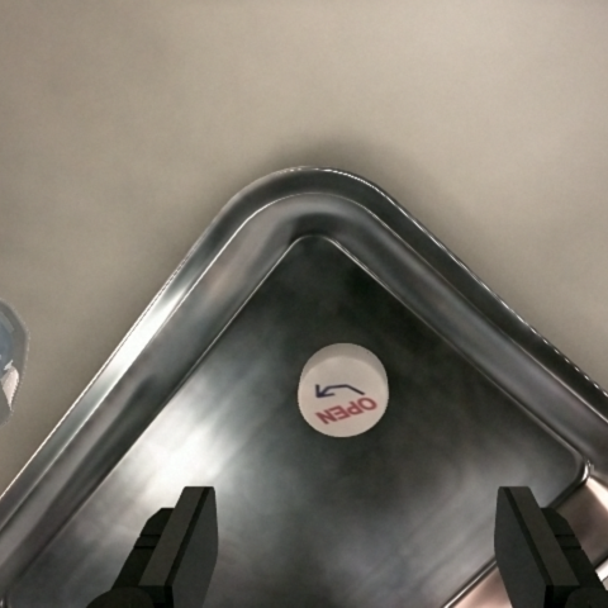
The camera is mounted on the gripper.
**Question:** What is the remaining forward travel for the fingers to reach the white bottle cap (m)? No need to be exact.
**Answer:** The white bottle cap: 0.06 metres.

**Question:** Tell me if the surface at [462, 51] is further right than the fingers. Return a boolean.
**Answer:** true

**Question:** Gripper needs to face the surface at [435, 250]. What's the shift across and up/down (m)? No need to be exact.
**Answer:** That's 0.02 metres right and 0.06 metres up.

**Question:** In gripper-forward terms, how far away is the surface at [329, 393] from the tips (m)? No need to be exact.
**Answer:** 0.06 metres or so.

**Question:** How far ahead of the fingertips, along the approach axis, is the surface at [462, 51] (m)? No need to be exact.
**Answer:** About 0.07 metres.

